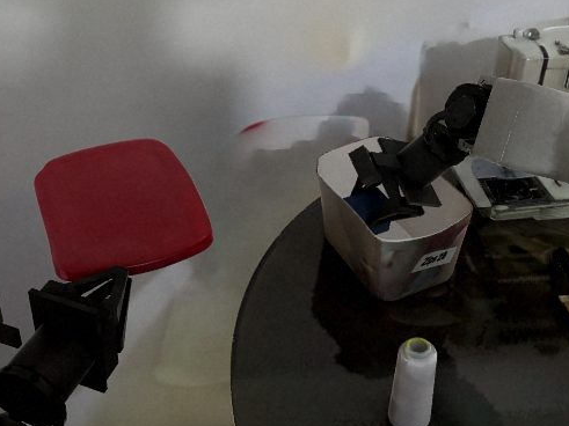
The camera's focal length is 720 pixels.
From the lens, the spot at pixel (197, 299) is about 1.432 m away.
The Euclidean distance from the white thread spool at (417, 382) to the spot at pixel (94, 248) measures 0.356 m.
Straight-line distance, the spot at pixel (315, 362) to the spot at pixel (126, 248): 0.282 m.
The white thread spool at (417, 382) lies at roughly 0.739 m from the camera.
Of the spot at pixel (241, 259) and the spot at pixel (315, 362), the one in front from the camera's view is the spot at pixel (315, 362).
